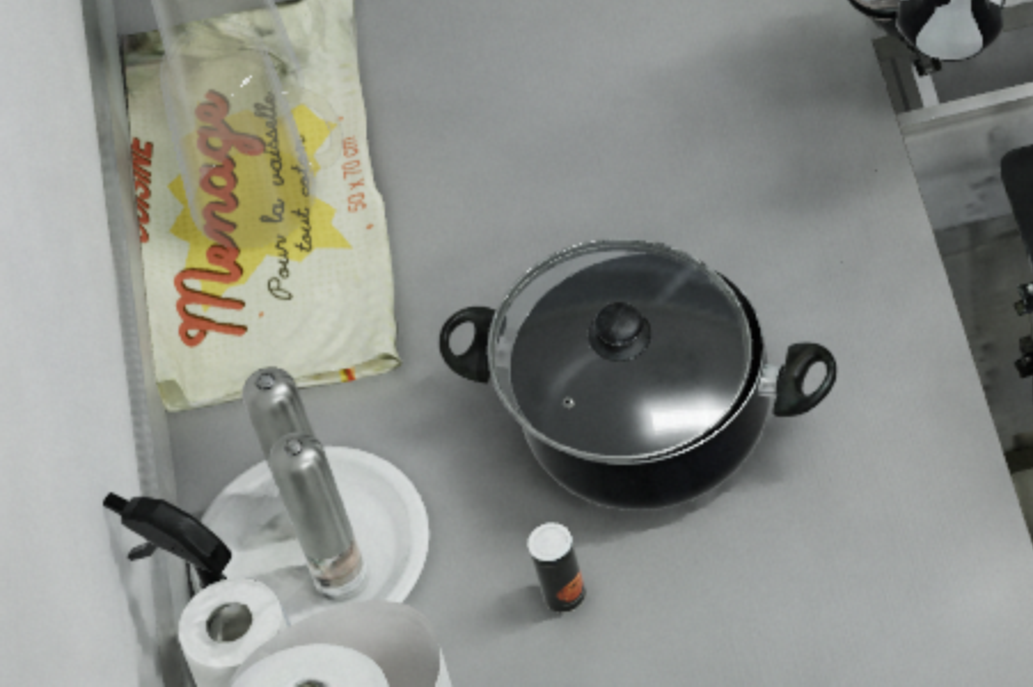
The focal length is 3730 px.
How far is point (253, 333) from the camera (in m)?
3.699
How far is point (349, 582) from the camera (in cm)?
347.1
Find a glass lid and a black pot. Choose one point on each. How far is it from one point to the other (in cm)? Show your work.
Glass lid: at (640, 378), depth ~ 345.4 cm
Black pot: at (660, 488), depth ~ 345.7 cm
Gap in the image plane ~ 10.4 cm
Depth gap = 345.7 - 345.4 = 0.3 cm
Distance = sqrt(gap in the image plane**2 + depth gap**2) = sqrt(10.4**2 + 0.3**2) = 10.4 cm
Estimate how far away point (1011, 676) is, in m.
3.354
